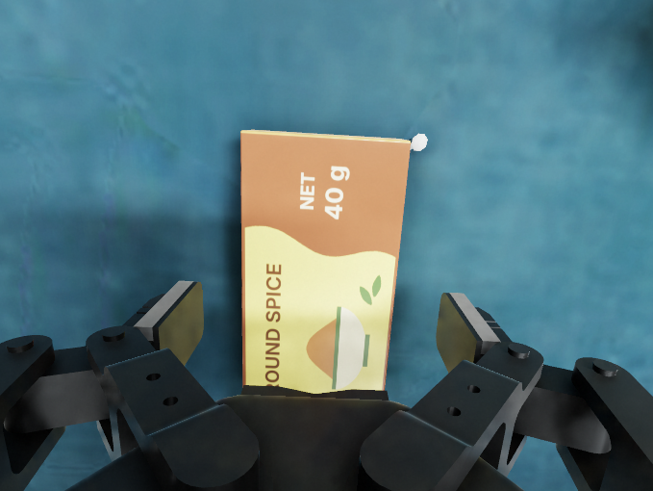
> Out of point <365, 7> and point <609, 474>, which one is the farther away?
point <365, 7>
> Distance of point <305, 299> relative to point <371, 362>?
3.8 centimeters
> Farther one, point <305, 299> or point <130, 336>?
point <305, 299>
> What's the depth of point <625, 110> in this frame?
15.7 centimeters
